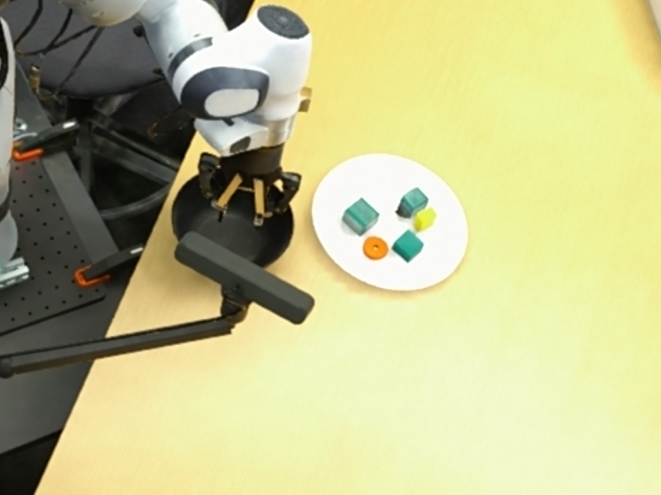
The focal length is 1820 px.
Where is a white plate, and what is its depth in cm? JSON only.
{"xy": [440, 250], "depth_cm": 263.6}
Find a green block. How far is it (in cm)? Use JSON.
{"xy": [362, 216], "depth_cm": 260.7}
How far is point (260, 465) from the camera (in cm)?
241.7
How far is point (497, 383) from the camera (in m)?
2.553
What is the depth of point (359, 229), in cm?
260.6
